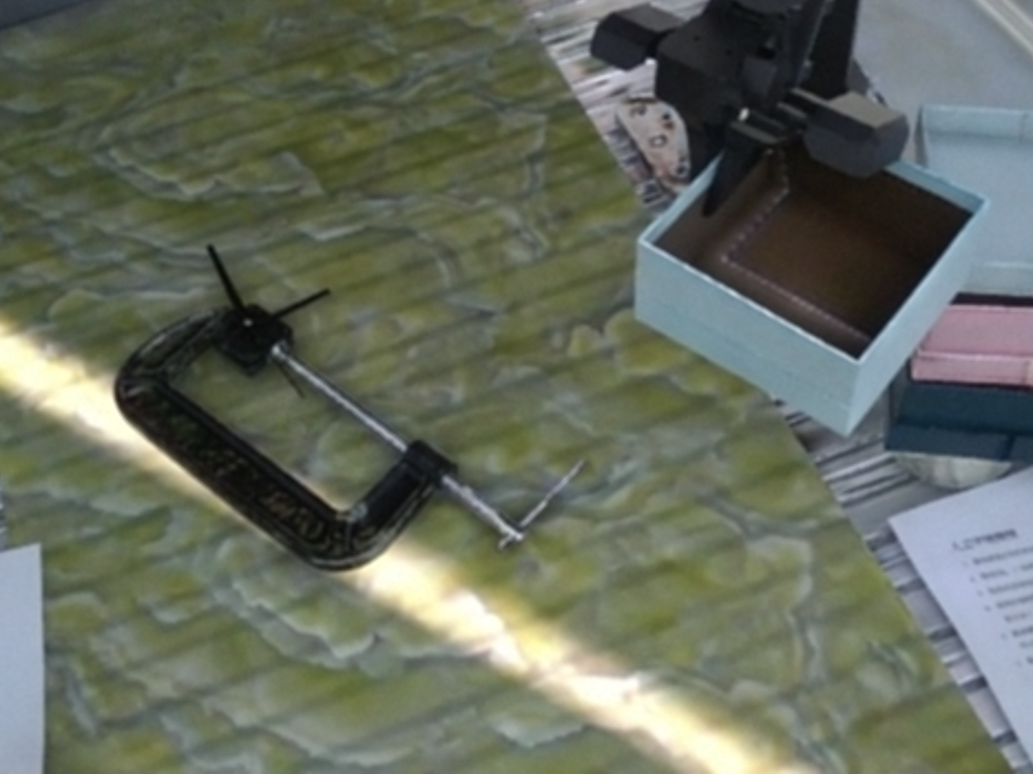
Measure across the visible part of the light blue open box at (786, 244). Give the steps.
Actual span ≈ 16.0 cm
Endpoints: (687, 188), (931, 326)
Span in the image = √((931 − 687)² + (326 − 188)²) = 280 px
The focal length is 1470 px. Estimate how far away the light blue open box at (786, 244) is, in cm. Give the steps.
Depth = focal length × actual span ÷ span in the image = 1470 × 16.0 ÷ 280 = 84.0 cm
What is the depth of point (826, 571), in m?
1.069
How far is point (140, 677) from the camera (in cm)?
106.5
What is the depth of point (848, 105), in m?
0.822
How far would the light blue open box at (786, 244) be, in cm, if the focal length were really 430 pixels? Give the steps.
Depth = focal length × actual span ÷ span in the image = 430 × 16.0 ÷ 280 = 24.6 cm
